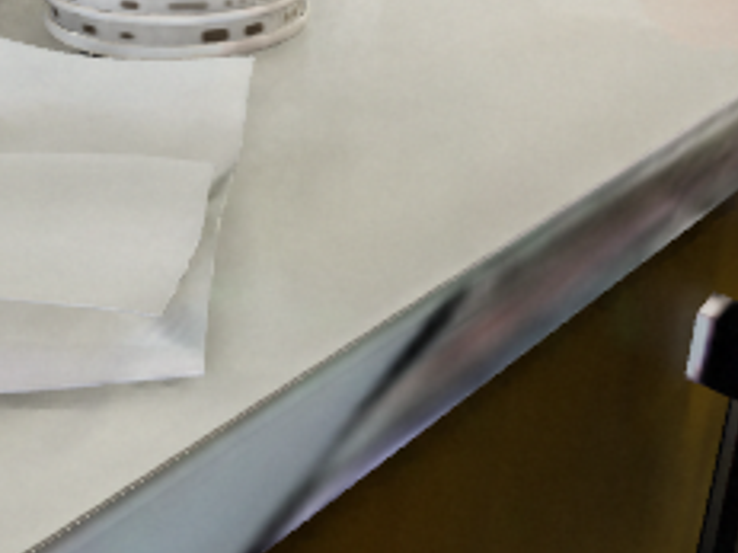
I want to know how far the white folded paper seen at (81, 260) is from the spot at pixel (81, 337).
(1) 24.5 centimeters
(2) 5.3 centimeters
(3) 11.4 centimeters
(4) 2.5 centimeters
(4)
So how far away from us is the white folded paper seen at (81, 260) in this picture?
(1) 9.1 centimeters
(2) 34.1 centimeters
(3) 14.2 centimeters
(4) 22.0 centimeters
(4)
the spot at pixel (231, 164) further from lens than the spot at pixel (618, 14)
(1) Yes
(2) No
(2)
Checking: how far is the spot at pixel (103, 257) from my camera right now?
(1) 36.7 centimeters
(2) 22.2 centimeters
(2)
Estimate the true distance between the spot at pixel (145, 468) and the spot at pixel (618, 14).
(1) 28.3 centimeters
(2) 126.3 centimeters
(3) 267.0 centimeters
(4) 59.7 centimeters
(1)
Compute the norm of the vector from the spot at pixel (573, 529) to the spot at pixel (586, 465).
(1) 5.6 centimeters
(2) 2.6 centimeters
(2)
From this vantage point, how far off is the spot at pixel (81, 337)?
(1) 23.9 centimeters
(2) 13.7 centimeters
(1)
